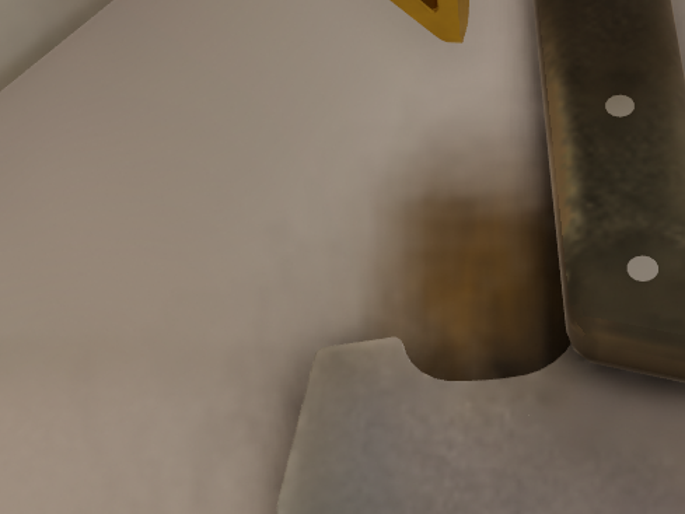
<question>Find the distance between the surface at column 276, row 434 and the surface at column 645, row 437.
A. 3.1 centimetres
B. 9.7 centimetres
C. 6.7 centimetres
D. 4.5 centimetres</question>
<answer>C</answer>
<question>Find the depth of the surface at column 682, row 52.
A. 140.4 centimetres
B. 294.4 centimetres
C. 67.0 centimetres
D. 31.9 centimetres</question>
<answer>D</answer>
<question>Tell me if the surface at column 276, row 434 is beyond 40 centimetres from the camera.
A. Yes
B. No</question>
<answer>B</answer>
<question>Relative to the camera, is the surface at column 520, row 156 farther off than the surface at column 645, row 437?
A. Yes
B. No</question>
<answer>A</answer>
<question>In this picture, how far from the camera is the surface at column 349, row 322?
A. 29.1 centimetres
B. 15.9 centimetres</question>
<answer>A</answer>
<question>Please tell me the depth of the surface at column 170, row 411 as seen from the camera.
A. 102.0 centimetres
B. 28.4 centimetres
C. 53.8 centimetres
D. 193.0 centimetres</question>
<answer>B</answer>
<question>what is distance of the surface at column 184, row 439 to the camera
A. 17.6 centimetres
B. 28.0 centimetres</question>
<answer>B</answer>
